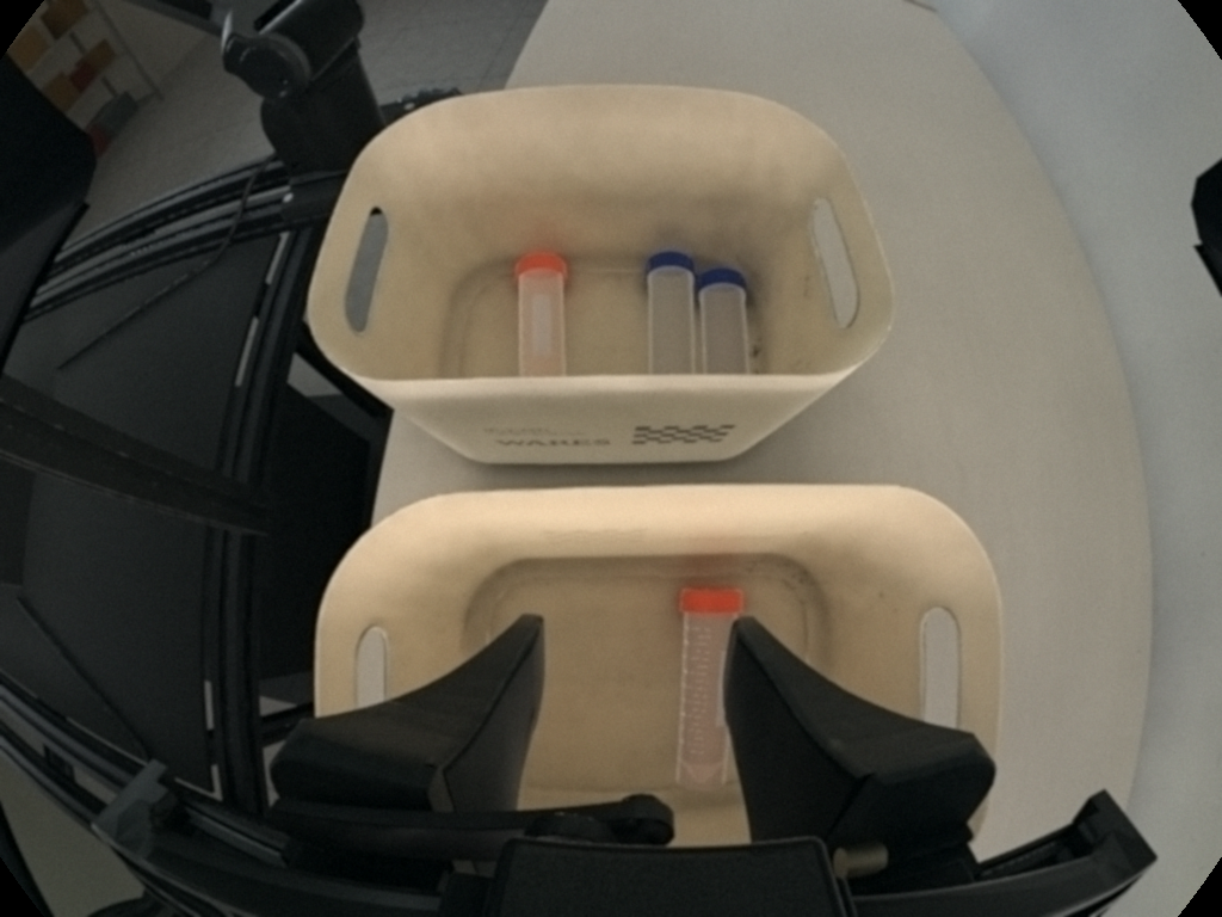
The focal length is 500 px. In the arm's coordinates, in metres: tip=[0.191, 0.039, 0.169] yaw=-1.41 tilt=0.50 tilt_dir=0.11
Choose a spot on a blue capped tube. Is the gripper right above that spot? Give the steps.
Blue capped tube: pixel (664, 321)
Going straight down, the gripper lands at: (621, 618)
Offset right in the image ~ 0.018 m
Offset up in the image ~ 0.178 m
Image right, in the arm's axes = (cos(yaw), sin(yaw)) = (cos(-1.41), sin(-1.41)) = (0.160, -0.987)
Image up, in the arm's axes = (-sin(yaw), cos(yaw)) = (0.987, 0.160)
Move = offset right * image right + offset up * image up = 0.018 * (0.160, -0.987) + 0.178 * (0.987, 0.160) = (0.179, 0.011) m
New position = tip + move = (0.191, 0.039) + (0.179, 0.011) = (0.370, 0.050) m
Distance to move = sqrt(0.179**2 + 0.011**2) = 0.179 m
Lined up (within 0.02 m)? 0.179 >= 0.02, so no
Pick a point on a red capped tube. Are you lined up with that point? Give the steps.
Red capped tube: pixel (536, 339)
Going straight down, the gripper lands at: (621, 618)
Offset right in the image ~ -0.060 m
Offset up in the image ~ 0.161 m
Image right, in the arm's axes = (cos(yaw), sin(yaw)) = (cos(-1.41), sin(-1.41)) = (0.160, -0.987)
Image up, in the arm's axes = (-sin(yaw), cos(yaw)) = (0.987, 0.160)
Move = offset right * image right + offset up * image up = -0.060 * (0.160, -0.987) + 0.161 * (0.987, 0.160) = (0.149, 0.085) m
New position = tip + move = (0.191, 0.039) + (0.149, 0.085) = (0.340, 0.124) m
Distance to move = sqrt(0.149**2 + 0.085**2) = 0.172 m
Lined up (within 0.02 m)? 0.172 >= 0.02, so no
